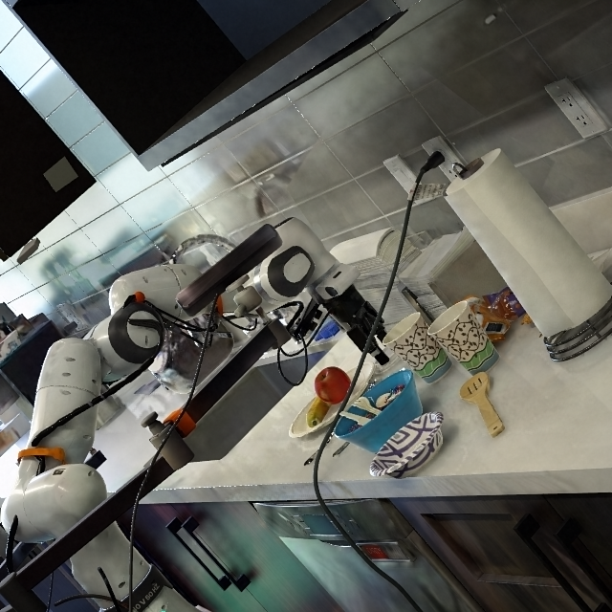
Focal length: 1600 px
**delta depth the point at 409,33 vs the paper towel roll at 537,235? Reply in plain English.**
It's 0.38 metres deeper.

**delta depth the folded paper towels at 360,247 vs the paper cup at 458,339? Reply in plain English.**
It's 0.61 metres deeper.

**delta depth the point at 123,44 vs the point at 98,541? Reply in plain English.**
It's 0.52 metres deeper.

**delta depth the point at 194,55 vs the patterned paper dish at 411,439? Reply in plain English.**
It's 0.59 metres deeper.

**How far off is the point at 269,341 from whoever took this picture? Reply in plain English.**
2.25 metres, roughly.

**Find the distance between the point at 522,226 and the camera. Reply in plain English.**
It's 2.46 metres away.

